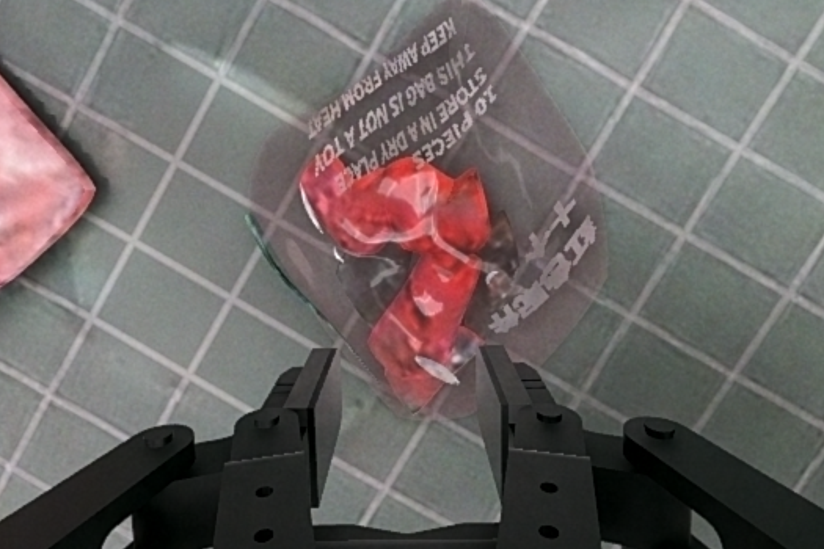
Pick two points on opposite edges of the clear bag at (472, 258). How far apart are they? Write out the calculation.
Physical size: about 13.4 cm
Opposite edges: (343, 89), (548, 357)
Size in the image = sqrt((548 - 343)^2 + (357 - 89)^2) = 337 px
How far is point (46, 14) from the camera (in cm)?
22.7
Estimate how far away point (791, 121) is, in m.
0.217
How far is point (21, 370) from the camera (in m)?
0.242
